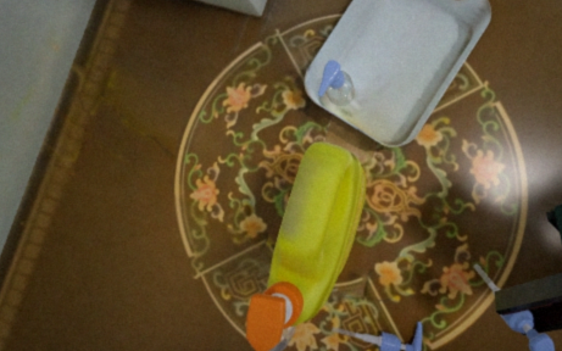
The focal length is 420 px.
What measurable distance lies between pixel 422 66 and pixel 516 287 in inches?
11.31

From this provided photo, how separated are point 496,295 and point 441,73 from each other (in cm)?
27.7

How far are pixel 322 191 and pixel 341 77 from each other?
0.19 m

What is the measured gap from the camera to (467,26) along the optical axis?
1.617 ft

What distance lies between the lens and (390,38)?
1.693 ft

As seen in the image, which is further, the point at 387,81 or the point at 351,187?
the point at 387,81

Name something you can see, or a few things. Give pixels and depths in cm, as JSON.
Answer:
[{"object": "white basket", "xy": [390, 60], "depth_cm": 51.5}, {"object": "blue pump cap", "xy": [390, 346], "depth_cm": 48.4}, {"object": "yellow jug", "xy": [324, 195], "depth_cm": 29.9}]

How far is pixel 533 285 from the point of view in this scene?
0.32 meters

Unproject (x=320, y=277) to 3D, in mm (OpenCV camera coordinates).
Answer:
(33, 80, 341)

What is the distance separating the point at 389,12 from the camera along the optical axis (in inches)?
20.38

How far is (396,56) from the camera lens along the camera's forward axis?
0.51m

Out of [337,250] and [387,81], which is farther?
[387,81]

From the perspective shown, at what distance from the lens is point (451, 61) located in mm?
497

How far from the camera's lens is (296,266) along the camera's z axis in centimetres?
32.7

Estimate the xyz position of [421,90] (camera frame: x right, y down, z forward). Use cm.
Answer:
(17.7, -10.6, 50.5)

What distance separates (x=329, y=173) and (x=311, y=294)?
105mm

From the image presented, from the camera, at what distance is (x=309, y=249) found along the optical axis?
30.3cm
